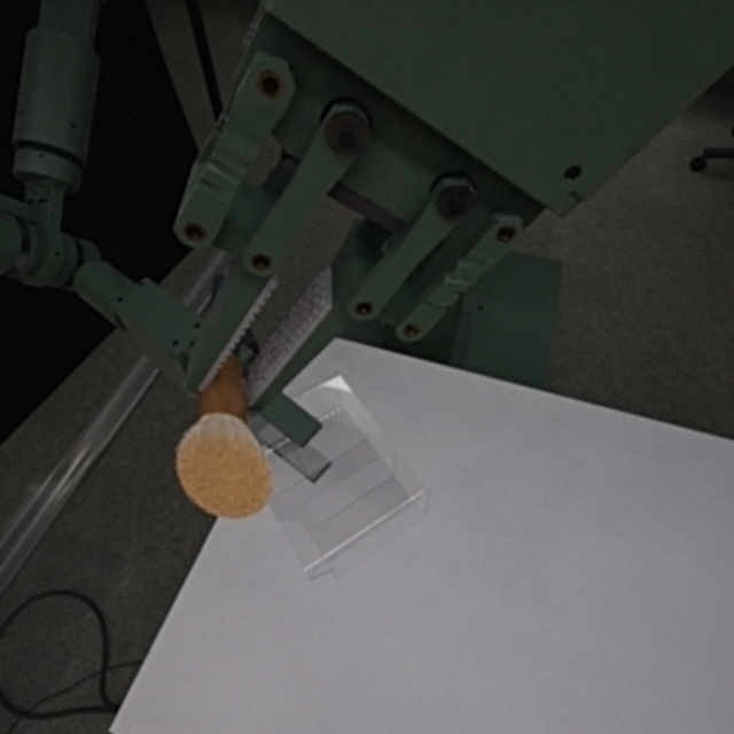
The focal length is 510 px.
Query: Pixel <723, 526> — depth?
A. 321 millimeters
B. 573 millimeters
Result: B.
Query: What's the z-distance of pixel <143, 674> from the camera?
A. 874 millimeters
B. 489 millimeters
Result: B.
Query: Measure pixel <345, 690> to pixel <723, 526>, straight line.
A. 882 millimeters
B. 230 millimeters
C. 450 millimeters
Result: C.
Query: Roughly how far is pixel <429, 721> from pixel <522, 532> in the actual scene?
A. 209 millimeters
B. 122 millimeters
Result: A.
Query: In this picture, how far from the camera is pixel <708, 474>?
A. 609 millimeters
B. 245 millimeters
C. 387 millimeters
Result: A.
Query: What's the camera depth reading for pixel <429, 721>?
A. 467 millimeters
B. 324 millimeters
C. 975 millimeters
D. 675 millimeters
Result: A.
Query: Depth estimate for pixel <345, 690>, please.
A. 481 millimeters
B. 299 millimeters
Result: A.
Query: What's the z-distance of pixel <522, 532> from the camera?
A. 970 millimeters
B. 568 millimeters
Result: B.
